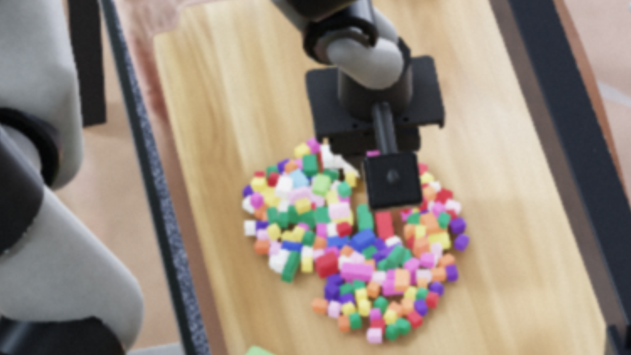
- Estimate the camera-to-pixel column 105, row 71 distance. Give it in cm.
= 417
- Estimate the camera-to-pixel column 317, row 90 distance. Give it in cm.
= 340
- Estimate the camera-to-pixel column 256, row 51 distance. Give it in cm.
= 359
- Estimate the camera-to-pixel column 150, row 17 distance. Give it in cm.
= 364
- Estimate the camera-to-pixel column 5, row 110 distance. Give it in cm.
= 294
